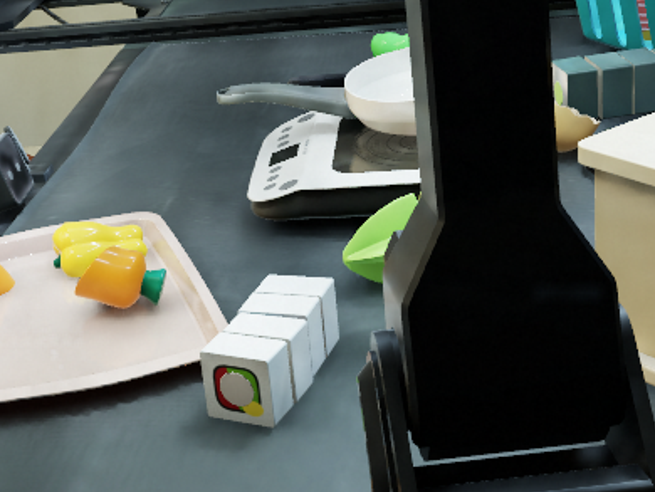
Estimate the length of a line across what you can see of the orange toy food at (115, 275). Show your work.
Actual size ≈ 4.4 cm
Endpoints: (87, 268), (162, 288)
Apparent size = sqrt((162 - 87)^2 + (288 - 268)^2) = 78 px
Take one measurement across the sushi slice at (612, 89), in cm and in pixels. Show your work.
Actual size ≈ 4.6 cm
Endpoints: (607, 54), (617, 117)
Apparent size = sqrt((617 - 607)^2 + (117 - 54)^2) = 64 px
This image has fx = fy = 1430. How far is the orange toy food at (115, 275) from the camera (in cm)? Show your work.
Depth = focal length * actual size / apparent size = 1430 * 4.4 / 78 = 80.7 cm
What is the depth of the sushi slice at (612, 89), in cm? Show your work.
Depth = focal length * actual size / apparent size = 1430 * 4.6 / 64 = 102.8 cm
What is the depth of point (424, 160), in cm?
46.8
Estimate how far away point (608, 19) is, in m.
1.124
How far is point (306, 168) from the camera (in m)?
0.900
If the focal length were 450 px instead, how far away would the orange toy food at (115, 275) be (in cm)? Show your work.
Depth = focal length * actual size / apparent size = 450 * 4.4 / 78 = 25.4 cm
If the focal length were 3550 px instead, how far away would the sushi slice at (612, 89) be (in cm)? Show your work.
Depth = focal length * actual size / apparent size = 3550 * 4.6 / 64 = 255.2 cm
